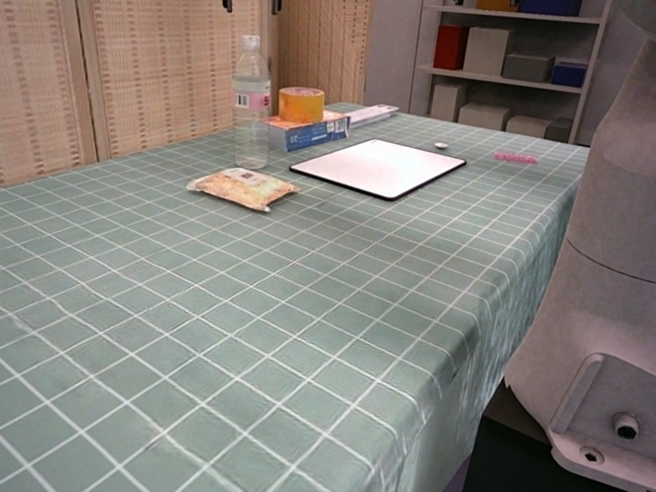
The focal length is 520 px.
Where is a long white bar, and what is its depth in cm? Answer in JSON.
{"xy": [373, 116], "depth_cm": 132.3}
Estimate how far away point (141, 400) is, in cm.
41.7
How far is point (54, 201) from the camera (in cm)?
76.2
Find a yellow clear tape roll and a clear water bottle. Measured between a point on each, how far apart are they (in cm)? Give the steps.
Yellow clear tape roll: pixel (292, 103), depth ~ 106.3 cm
Clear water bottle: pixel (255, 87), depth ~ 87.5 cm
Gap across the image ~ 5.6 cm
Depth gap = 106.3 - 87.5 = 18.8 cm
Distance = sqrt(gap across the image**2 + depth gap**2) = sqrt(5.6**2 + 18.8**2) = 19.6 cm
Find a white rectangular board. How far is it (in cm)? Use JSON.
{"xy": [392, 162], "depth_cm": 101.0}
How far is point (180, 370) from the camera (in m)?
0.452
